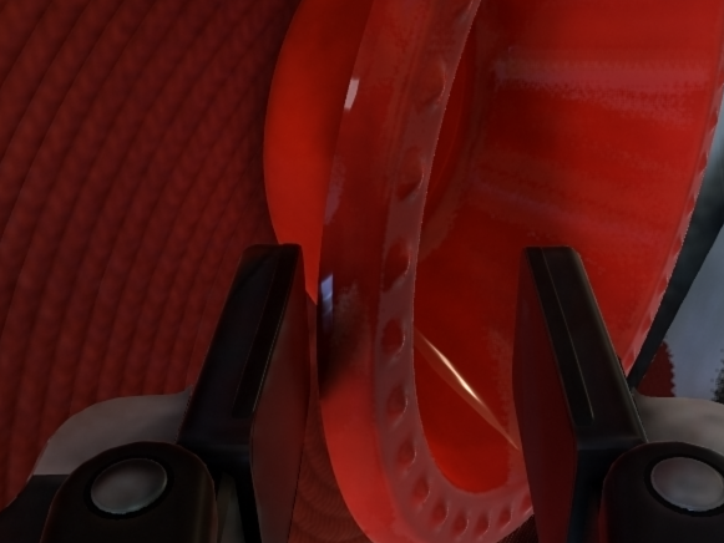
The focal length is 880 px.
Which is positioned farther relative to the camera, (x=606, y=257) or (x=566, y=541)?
(x=606, y=257)

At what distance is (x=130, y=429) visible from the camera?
0.08 meters

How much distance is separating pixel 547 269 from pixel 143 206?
0.07m

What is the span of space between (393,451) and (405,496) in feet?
0.04

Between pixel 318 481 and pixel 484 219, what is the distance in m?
0.07

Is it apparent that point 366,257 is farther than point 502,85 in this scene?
No

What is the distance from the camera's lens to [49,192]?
12.2 cm

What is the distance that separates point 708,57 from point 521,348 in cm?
12.1

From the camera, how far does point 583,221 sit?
20.9 cm

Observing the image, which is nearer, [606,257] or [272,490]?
[272,490]

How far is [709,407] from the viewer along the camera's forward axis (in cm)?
8.0

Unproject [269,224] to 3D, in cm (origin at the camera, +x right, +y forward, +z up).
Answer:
(-1.7, 16.1, 0.8)

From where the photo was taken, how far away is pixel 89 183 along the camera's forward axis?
126mm

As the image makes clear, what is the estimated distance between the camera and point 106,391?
0.14 meters

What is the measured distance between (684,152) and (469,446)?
91mm

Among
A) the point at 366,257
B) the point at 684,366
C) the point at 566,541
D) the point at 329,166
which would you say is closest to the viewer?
the point at 566,541

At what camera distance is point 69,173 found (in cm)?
12.3

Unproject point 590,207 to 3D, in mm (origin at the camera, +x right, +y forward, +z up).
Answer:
(55, 209, 15)

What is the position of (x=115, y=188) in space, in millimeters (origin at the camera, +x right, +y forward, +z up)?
(-36, 130, 12)

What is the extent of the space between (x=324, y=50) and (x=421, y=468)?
63 mm

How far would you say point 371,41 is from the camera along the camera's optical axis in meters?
0.09

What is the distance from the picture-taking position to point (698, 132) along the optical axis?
202mm

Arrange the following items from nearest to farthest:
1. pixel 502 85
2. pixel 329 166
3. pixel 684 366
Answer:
pixel 329 166 → pixel 502 85 → pixel 684 366
